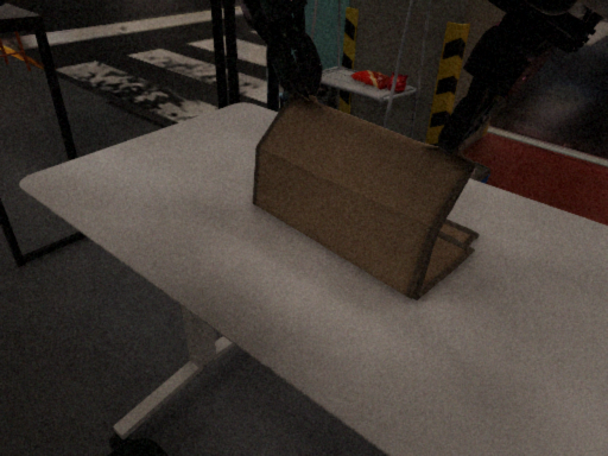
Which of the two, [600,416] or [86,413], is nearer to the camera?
[600,416]

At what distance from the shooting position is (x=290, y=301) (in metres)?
0.618

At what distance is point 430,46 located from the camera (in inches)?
94.93

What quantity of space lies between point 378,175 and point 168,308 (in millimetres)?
1277

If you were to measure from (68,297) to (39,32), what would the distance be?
94.0 cm

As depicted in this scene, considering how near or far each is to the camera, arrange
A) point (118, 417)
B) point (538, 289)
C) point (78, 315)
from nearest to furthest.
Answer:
1. point (538, 289)
2. point (118, 417)
3. point (78, 315)

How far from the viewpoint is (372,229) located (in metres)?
0.644

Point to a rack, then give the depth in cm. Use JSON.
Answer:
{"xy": [339, 80], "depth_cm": 253.7}

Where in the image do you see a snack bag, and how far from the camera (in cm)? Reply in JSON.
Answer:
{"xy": [379, 81], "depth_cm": 243.3}

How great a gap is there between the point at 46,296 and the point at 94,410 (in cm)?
58.9

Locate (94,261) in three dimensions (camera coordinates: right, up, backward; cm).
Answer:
(-86.5, -14.0, -190.9)

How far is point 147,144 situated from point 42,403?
0.896m

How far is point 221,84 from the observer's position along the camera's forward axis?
96.05 inches

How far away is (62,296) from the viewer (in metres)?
1.735

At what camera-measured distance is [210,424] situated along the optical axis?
1.324 meters

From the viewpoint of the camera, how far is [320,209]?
2.293 ft

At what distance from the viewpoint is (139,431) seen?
1.298 meters

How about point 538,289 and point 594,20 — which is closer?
point 594,20

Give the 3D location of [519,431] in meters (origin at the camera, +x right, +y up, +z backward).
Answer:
(0.220, -0.208, -0.473)
